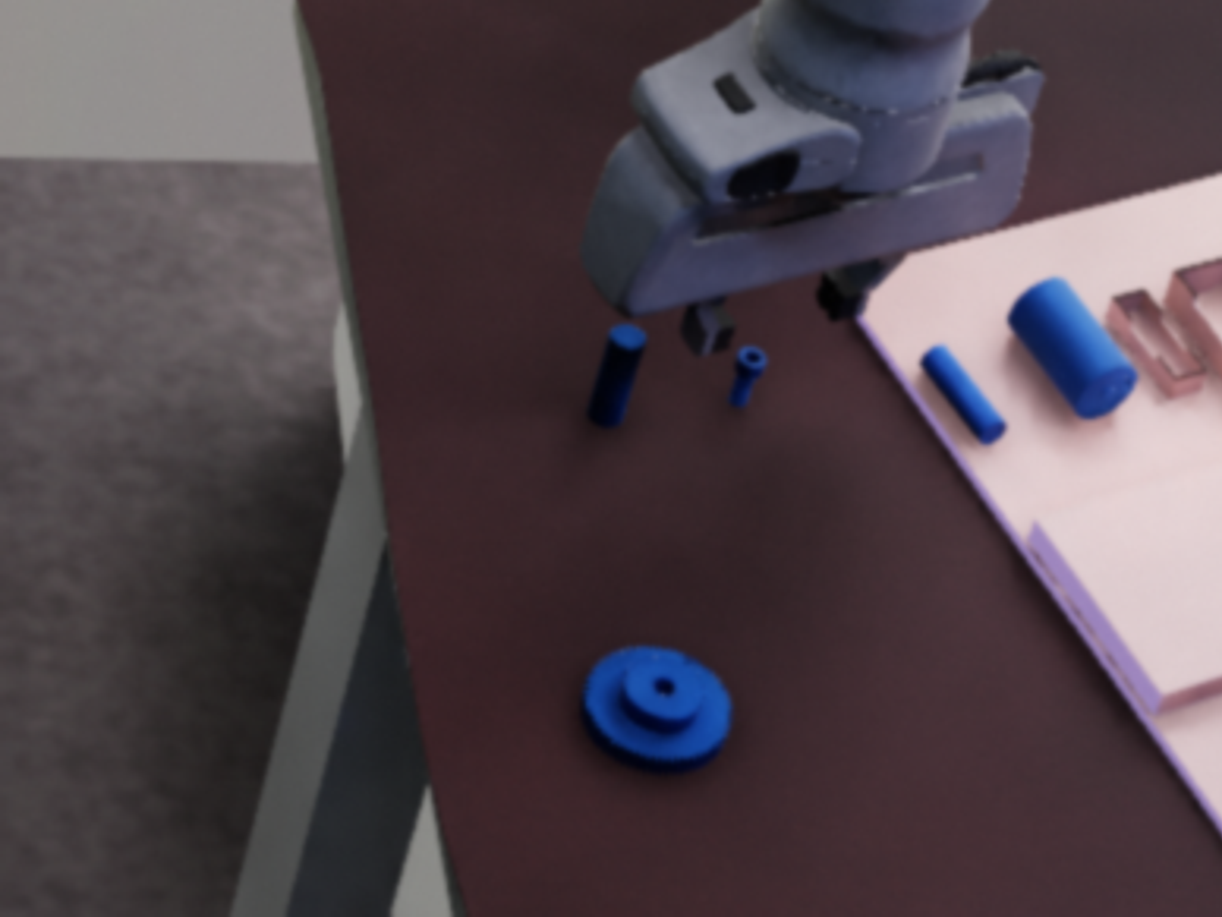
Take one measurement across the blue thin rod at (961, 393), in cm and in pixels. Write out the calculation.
Physical size ≈ 5.2 cm
Endpoints: (928, 350), (997, 439)
Size in the image = √((997 − 928)² + (439 − 350)²) = 113 px
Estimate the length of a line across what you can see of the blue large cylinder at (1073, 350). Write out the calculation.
Physical size ≈ 6.6 cm
Endpoints: (1027, 290), (1118, 407)
Size in the image = √((1118 − 1027)² + (407 − 290)²) = 148 px
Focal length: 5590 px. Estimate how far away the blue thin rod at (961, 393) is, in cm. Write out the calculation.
Distance = focal length × physical size ÷ size in the image = 5590 × 5.2 ÷ 113 = 257.2 cm
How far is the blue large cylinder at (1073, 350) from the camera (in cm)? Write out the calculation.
Distance = focal length × physical size ÷ size in the image = 5590 × 6.6 ÷ 148 = 249.3 cm
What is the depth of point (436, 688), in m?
2.28
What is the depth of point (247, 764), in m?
3.32
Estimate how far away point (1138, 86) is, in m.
2.65
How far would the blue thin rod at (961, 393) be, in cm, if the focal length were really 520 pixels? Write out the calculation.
Distance = focal length × physical size ÷ size in the image = 520 × 5.2 ÷ 113 = 23.9 cm
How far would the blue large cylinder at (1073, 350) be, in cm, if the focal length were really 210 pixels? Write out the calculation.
Distance = focal length × physical size ÷ size in the image = 210 × 6.6 ÷ 148 = 9.4 cm
